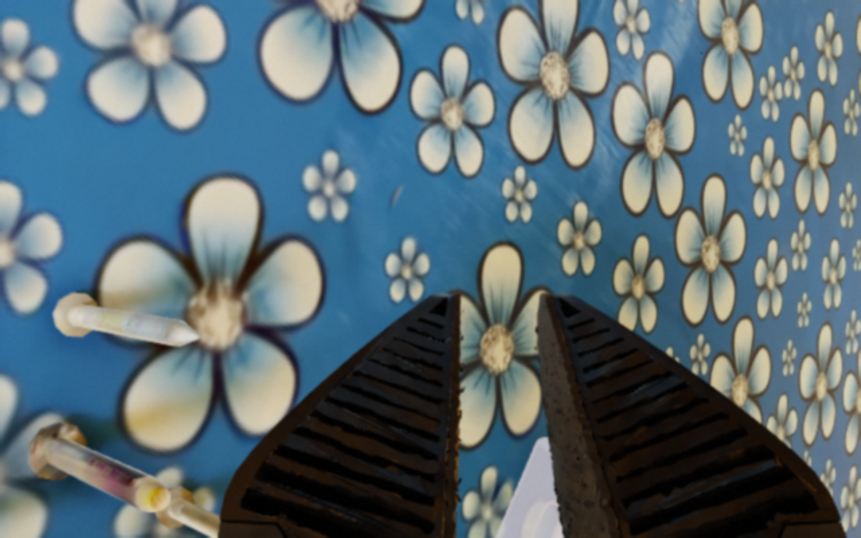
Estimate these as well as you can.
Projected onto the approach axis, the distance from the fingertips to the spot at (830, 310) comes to 23.0 cm.
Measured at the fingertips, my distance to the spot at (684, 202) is 22.9 cm.
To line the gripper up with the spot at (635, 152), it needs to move 6.5 cm right.
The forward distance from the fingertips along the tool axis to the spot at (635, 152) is 16.9 cm.
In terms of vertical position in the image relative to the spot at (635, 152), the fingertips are further down.
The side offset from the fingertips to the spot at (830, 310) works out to 20.1 cm right.
